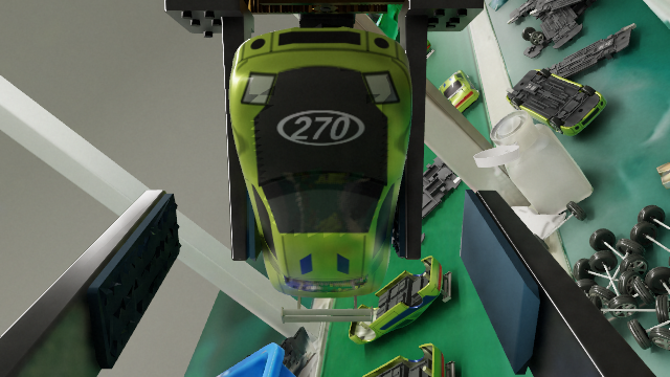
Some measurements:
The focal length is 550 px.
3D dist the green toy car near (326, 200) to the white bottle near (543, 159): 392 millimetres.
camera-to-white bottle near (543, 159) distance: 517 millimetres.
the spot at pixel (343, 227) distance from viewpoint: 185 millimetres.
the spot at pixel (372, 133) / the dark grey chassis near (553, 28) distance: 745 millimetres.
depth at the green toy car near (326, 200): 180 millimetres.
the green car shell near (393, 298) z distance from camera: 638 millimetres.
